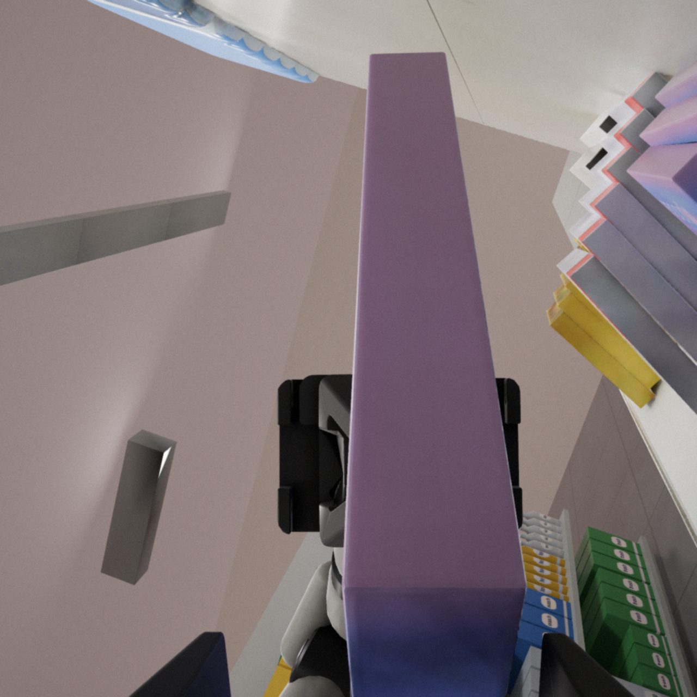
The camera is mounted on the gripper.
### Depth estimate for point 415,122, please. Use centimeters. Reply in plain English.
Looking through the camera, point 415,122 is about 16.1 centimeters away.

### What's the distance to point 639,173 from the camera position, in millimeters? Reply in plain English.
Seen from the camera, point 639,173 lies at a depth of 400 millimeters.

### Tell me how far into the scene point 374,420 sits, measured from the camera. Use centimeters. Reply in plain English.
Point 374,420 lies at roughly 10.0 centimeters from the camera.

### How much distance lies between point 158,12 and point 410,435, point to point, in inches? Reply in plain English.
The actual distance between point 158,12 and point 410,435 is close to 33.8 inches.

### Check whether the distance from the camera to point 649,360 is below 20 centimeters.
no

